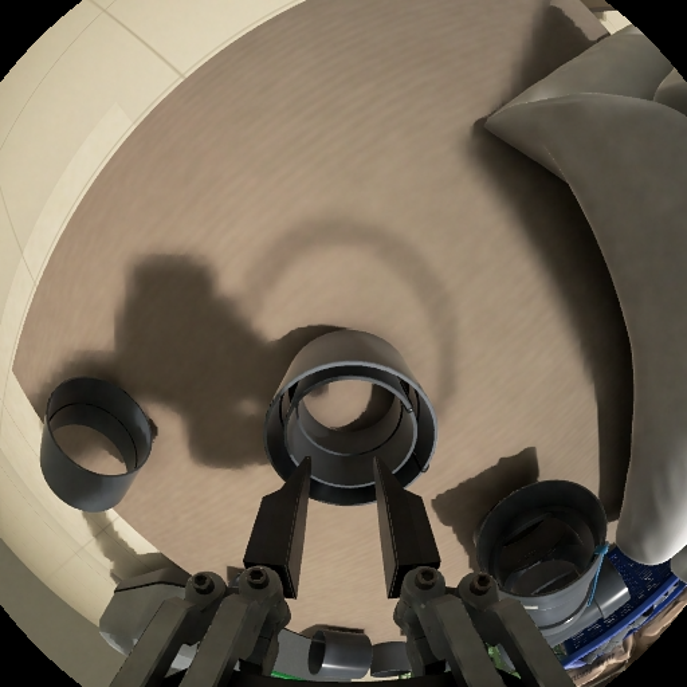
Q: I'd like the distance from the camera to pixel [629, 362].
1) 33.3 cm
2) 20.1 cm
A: 2
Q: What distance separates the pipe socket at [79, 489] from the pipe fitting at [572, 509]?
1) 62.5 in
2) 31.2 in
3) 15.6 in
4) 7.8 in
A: 3
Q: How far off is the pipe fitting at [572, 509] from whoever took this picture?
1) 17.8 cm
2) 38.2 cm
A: 1
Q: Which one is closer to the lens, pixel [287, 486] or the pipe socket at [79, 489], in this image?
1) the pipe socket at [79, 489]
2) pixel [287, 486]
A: 2
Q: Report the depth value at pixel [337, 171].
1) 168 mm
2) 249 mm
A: 1
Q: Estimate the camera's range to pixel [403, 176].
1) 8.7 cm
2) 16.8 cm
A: 2
